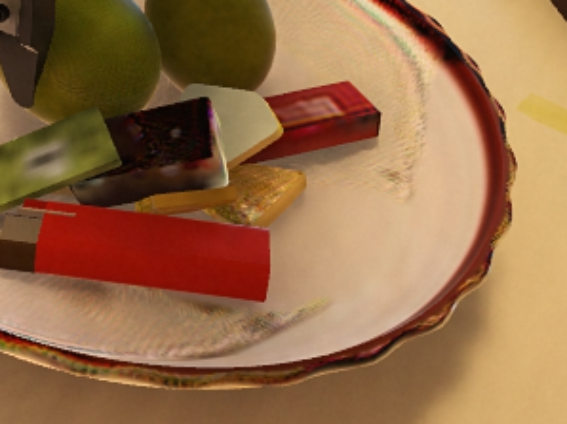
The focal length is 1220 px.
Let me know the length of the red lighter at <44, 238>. 78 mm.
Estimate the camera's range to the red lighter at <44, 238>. 351 mm.
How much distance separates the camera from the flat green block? 377 mm.
